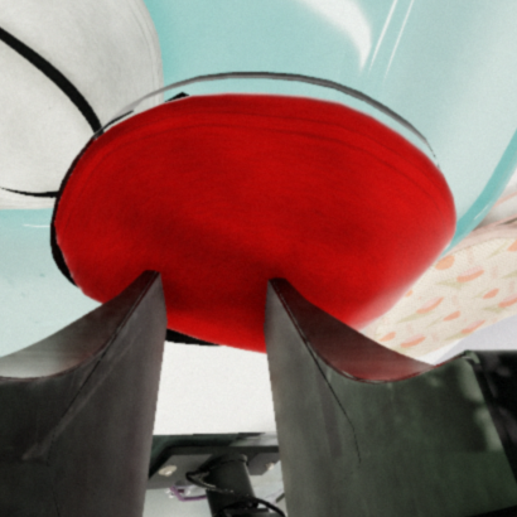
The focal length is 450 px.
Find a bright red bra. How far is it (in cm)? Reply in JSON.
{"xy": [194, 198], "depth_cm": 11.1}
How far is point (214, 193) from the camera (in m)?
0.110
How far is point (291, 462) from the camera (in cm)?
10.2
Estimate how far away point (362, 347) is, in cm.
7.8
